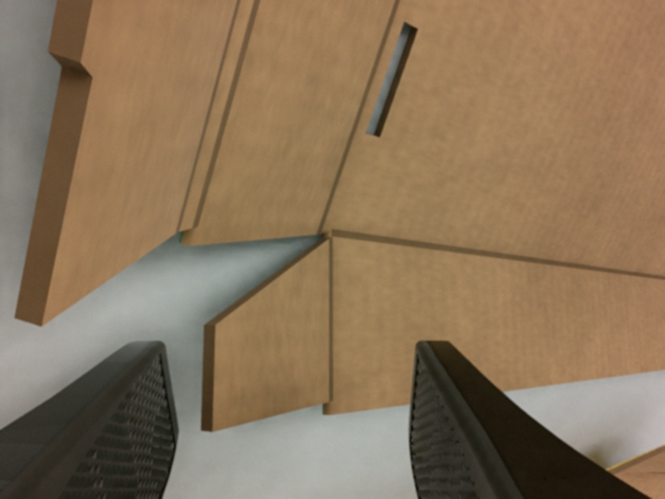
> Out of pixel [663, 353] and pixel [460, 140], which is closer in?
Pixel [460, 140] is nearer the lens.
> What distance separates pixel [601, 49] from the camera, in millimetres?
Pixel [601, 49] sits about 162 millimeters away.
> Next: pixel [595, 68] or pixel [338, 262], which is closer to the camera?
Pixel [338, 262], it seems.
> Distance of pixel [123, 339] from camera < 60 millimeters?
nope
> Estimate the distance between the camera and pixel [642, 133]. I need it in millimetres.
Roughly 196 millimeters from the viewpoint.
> What's the distance between pixel [338, 262] and pixel [595, 68], in millimetres?
Estimated: 101 millimeters.
